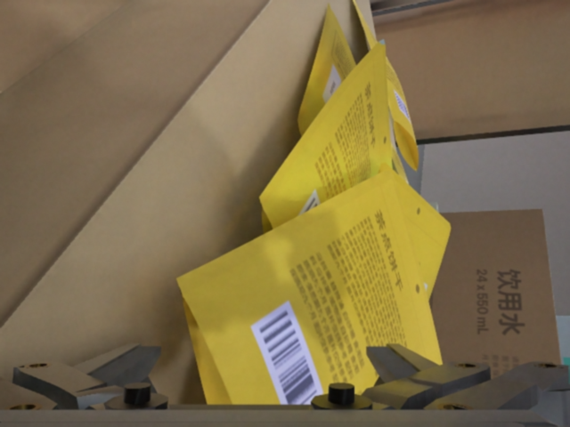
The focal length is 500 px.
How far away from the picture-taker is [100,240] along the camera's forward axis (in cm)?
17.5

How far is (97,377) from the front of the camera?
0.13m

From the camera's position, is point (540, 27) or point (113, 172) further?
point (540, 27)

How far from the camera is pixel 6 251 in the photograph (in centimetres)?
17.1

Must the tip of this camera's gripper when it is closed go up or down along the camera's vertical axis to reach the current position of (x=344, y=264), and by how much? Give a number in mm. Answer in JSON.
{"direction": "up", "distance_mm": 35}

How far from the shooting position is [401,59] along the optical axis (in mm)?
1166

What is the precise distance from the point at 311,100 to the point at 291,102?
0.01 meters

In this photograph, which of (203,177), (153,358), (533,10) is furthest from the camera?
(533,10)

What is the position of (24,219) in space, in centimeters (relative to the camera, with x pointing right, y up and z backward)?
(-9.7, -0.2, -18.5)

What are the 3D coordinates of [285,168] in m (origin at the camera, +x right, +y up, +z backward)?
(0.000, 0.022, -0.248)

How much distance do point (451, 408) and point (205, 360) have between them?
113 millimetres

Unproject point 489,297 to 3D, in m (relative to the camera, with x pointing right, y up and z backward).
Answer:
(0.436, -0.180, -1.059)

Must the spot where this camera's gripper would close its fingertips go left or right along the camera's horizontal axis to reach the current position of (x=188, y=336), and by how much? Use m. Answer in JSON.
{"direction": "left", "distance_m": 0.035}

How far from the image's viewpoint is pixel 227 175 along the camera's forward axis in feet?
0.85

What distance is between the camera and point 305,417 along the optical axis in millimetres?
68

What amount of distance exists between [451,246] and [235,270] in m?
1.07

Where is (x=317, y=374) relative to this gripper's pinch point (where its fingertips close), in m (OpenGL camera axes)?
(0.021, -0.008, -0.018)

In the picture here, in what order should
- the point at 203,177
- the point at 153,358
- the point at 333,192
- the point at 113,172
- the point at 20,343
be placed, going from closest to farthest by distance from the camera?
the point at 20,343 < the point at 153,358 < the point at 113,172 < the point at 203,177 < the point at 333,192

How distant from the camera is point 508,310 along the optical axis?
1027 millimetres

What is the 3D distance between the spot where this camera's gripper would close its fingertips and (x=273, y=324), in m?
0.02

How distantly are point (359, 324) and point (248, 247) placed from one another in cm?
7.2

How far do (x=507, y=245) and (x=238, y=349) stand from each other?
1.08 metres

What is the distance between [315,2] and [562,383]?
1.195 ft

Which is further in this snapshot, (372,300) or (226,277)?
(372,300)

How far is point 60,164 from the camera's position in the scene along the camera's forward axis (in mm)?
215

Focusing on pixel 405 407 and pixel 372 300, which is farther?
pixel 372 300

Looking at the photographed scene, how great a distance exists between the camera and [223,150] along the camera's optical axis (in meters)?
0.26
